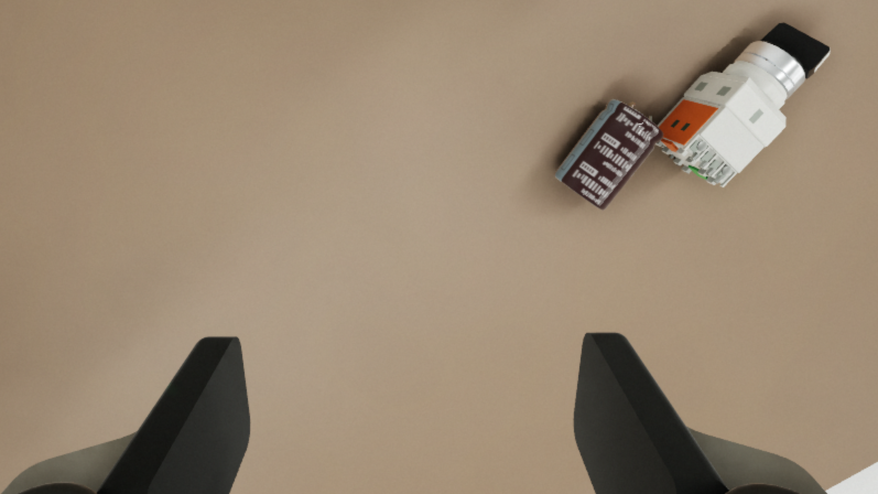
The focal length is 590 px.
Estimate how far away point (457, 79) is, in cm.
28.2
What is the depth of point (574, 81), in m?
0.284
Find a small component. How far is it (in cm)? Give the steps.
Location: (605, 179)
Opposite edges: (578, 194), (640, 113)
Apparent size = √((640 - 578)² + (194 - 113)²) = 102 px
True size ≈ 4.4 cm
Depth = focal length × true size / apparent size = 590 × 4.4 / 102 = 25.5 cm
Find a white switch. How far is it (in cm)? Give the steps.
Location: (749, 106)
Opposite edges: (719, 72), (779, 133)
Apparent size = √((779 - 719)² + (133 - 72)²) = 86 px
True size ≈ 3.8 cm
Depth = focal length × true size / apparent size = 590 × 3.8 / 86 = 26.1 cm
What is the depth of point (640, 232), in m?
0.311
